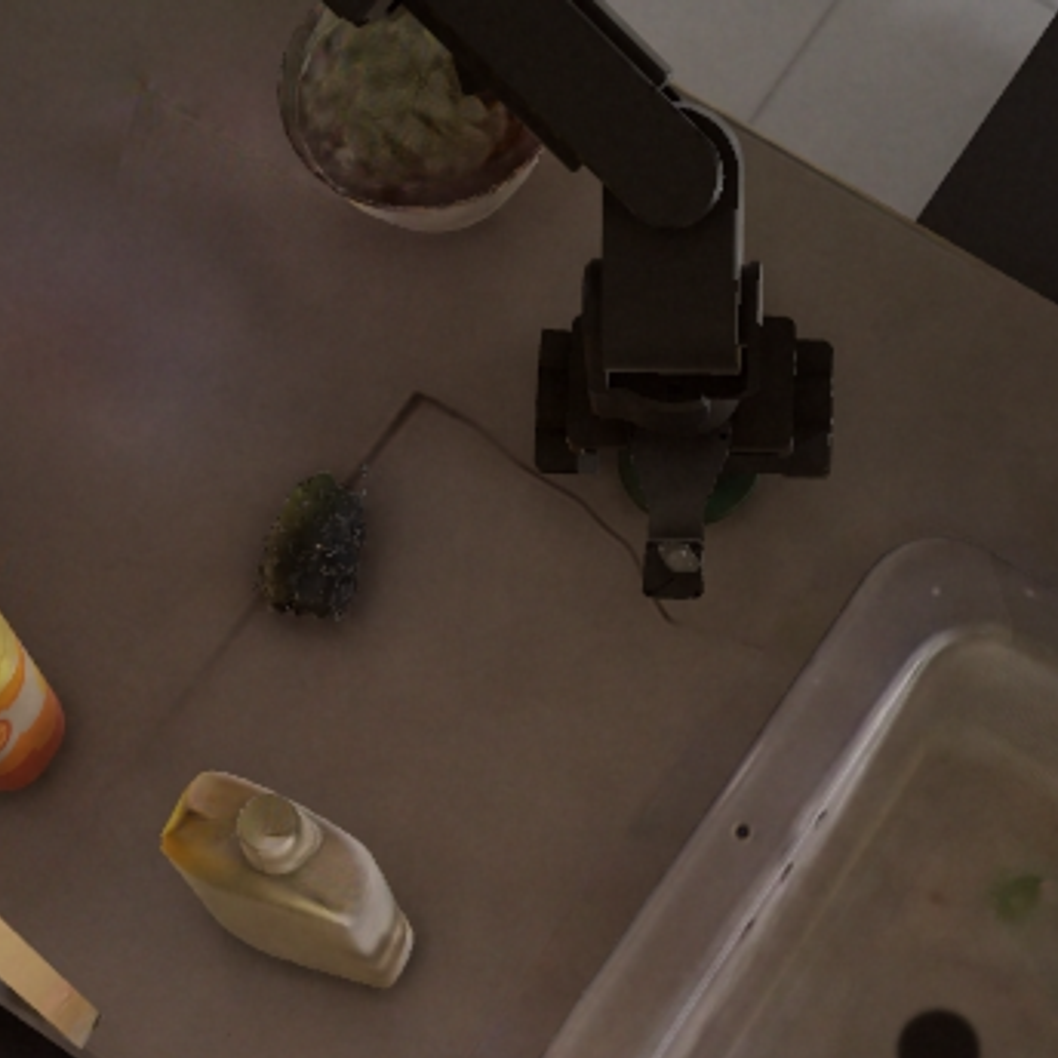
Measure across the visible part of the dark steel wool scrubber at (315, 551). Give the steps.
Real size ≈ 7.0 cm
Edges: (301, 617), (332, 475)
Apparent size = √((332 − 301)² + (617 − 475)²) = 145 px
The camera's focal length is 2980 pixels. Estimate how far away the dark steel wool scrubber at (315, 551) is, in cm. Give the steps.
Depth = focal length × real size ÷ apparent size = 2980 × 7.0 ÷ 145 = 143.9 cm
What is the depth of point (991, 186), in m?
2.14
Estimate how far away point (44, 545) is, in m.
1.45
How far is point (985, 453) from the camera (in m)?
1.45
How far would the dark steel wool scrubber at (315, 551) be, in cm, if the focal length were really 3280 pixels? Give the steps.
Depth = focal length × real size ÷ apparent size = 3280 × 7.0 ÷ 145 = 158.3 cm
